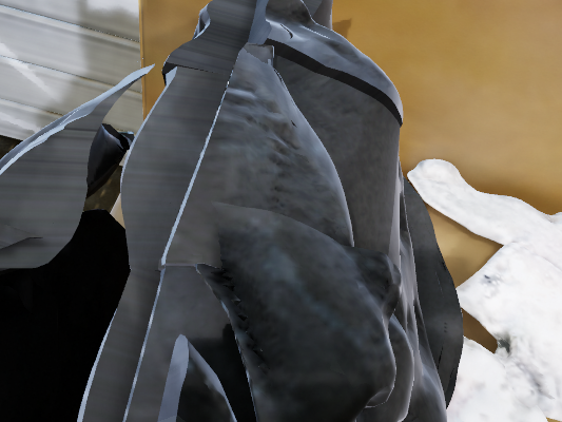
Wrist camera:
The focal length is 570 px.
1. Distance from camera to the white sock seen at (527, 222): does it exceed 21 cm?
yes
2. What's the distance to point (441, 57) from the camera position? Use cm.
Approximately 38.7 cm.
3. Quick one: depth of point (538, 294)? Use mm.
About 392 mm from the camera.
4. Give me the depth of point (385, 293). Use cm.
Looks like 15.5 cm.
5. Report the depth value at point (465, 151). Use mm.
It's 456 mm away.
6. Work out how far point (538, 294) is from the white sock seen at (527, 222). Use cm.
Roughly 7.0 cm in a straight line.
